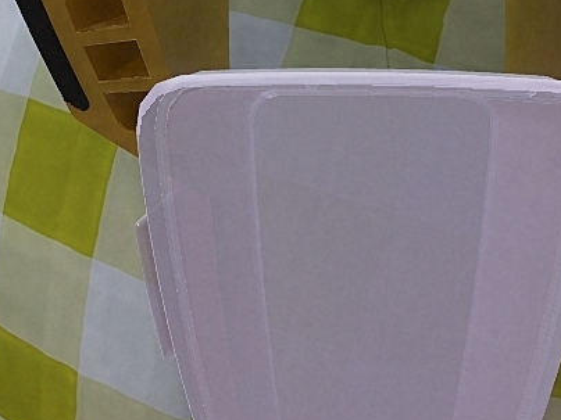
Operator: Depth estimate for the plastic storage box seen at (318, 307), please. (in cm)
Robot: 7.1
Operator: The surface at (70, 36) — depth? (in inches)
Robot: 2.8
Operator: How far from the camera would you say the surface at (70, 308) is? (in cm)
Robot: 18.5
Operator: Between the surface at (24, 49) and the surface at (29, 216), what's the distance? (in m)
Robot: 0.075
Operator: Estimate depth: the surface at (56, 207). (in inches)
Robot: 7.2
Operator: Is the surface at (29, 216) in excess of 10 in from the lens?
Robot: No
